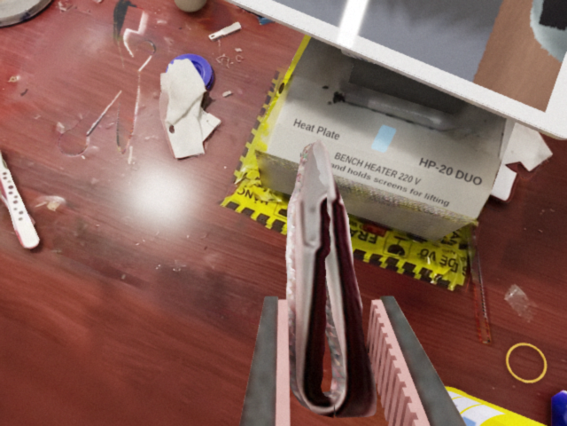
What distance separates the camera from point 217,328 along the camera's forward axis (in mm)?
342

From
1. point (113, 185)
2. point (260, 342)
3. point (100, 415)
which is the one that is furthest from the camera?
point (113, 185)

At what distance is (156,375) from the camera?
331 mm

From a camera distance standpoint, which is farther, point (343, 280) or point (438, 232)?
point (438, 232)

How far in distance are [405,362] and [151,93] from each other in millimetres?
398

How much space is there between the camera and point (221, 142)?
1.288 feet

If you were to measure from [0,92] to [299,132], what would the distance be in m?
0.352

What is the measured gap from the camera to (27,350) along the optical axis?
33.6 cm

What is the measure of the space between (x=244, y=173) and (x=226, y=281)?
111 mm

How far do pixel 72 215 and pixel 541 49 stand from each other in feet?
1.333

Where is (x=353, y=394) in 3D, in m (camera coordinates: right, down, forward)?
(0.021, 0.055, 0.113)

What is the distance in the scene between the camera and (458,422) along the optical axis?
7.6 centimetres

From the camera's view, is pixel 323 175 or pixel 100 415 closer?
pixel 323 175

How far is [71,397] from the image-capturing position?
1.069 ft

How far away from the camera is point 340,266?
0.127 m

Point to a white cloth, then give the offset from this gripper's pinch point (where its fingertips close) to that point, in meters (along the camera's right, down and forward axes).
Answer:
[182,93], offset (-0.117, -0.156, 0.256)

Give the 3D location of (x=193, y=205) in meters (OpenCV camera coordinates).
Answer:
(-0.090, -0.008, 0.374)

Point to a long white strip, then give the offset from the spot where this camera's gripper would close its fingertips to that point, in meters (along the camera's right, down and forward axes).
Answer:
[6, 190], offset (-0.289, -0.058, 0.250)

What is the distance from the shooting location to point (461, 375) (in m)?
0.332
